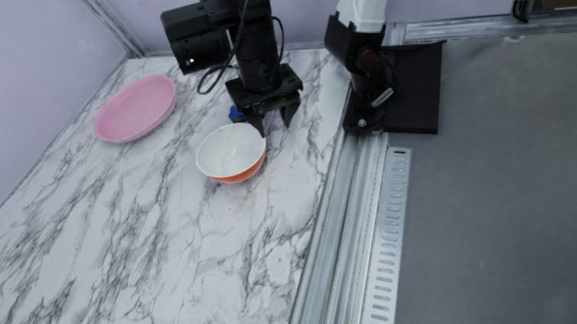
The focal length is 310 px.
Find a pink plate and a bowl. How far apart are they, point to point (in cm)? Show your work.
Pink plate: at (122, 127), depth ~ 72.1 cm
Bowl: at (221, 152), depth ~ 56.3 cm
Difference across the image ~ 28.2 cm
Depth difference = 72.1 - 56.3 = 15.8 cm
Straight-line distance = sqrt(difference across the image**2 + depth difference**2) = sqrt(28.2**2 + 15.8**2) = 32.3 cm
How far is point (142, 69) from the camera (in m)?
0.864
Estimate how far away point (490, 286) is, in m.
0.371
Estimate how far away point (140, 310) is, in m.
0.458
